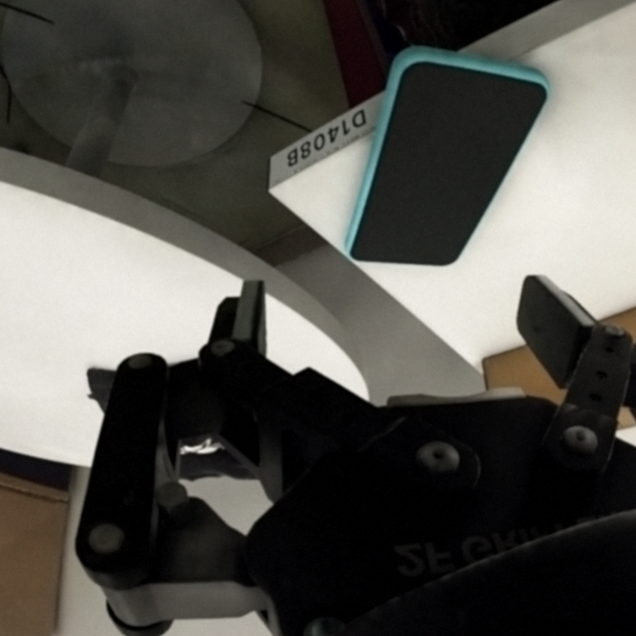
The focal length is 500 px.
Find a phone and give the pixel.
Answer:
(431, 193)

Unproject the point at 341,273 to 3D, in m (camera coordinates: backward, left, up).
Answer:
(-1.286, -0.060, 0.114)

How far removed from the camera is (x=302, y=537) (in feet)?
0.23

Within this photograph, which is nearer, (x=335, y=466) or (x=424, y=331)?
(x=335, y=466)

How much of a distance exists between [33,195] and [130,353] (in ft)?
0.68

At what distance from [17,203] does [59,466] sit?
66.01 inches

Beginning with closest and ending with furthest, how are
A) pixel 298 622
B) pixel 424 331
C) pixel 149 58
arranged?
pixel 298 622 < pixel 149 58 < pixel 424 331

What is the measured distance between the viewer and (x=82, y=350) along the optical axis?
0.42 meters

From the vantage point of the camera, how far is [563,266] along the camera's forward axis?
31.7 cm

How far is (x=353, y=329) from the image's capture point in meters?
1.19

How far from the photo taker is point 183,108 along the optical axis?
1.01 m

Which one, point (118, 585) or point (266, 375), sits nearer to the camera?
point (118, 585)

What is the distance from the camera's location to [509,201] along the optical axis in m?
0.26

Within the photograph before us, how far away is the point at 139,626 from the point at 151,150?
1.21 m

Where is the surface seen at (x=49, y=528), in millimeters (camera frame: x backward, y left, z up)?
(-1519, 953, -791)

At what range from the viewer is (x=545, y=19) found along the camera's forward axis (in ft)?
0.57

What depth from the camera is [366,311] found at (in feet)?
3.90

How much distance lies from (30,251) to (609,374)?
0.32 meters
